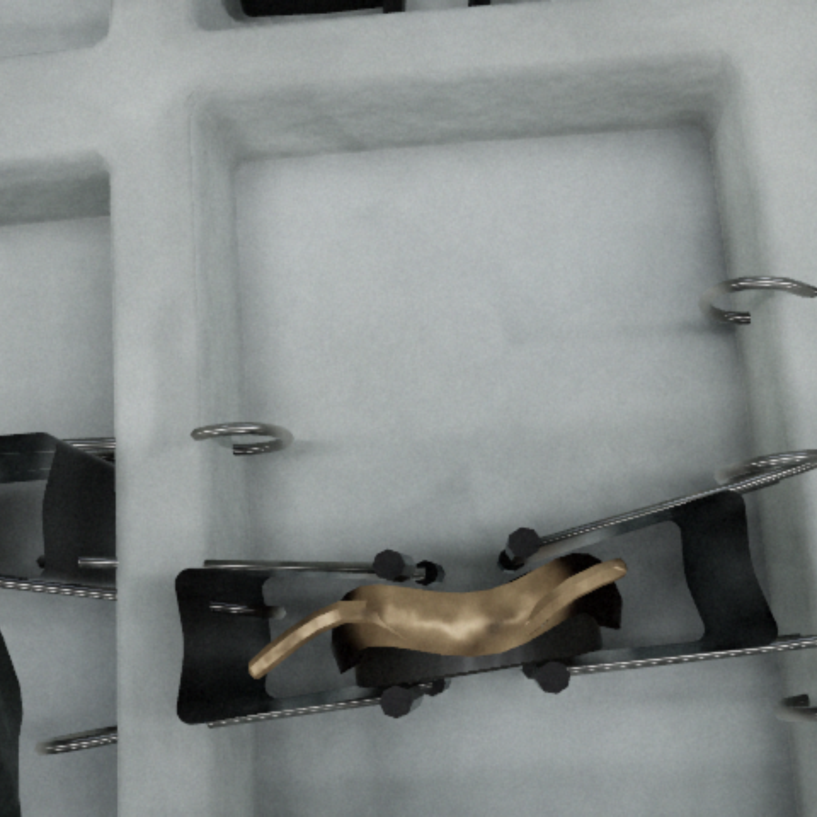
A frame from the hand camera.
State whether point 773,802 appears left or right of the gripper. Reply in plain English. right
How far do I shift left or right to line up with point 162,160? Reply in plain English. My estimate is 4.9 centimeters to the left.
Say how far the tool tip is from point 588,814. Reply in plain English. 8.3 centimeters away.
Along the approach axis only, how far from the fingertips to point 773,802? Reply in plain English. Around 3.6 centimeters to go.
